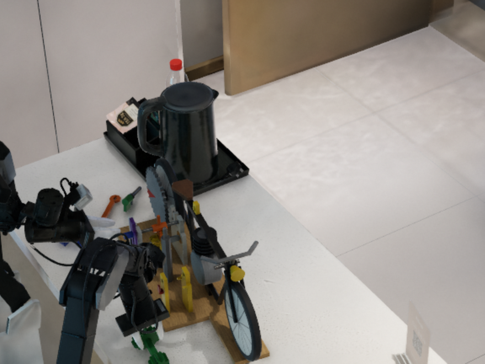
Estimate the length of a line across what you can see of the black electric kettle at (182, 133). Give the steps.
True span ≈ 19.6 cm
Edge pixels: (137, 133), (216, 133)
Apparent span = 216 − 137 = 79 px
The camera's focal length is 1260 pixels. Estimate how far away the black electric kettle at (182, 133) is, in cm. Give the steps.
Distance from the camera = focal length × true span ÷ apparent span = 1260 × 19.6 ÷ 79 = 312.6 cm
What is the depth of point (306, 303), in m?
2.825
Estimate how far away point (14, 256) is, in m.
3.393
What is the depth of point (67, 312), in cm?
233.8
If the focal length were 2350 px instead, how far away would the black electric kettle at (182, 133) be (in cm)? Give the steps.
Distance from the camera = focal length × true span ÷ apparent span = 2350 × 19.6 ÷ 79 = 583.0 cm
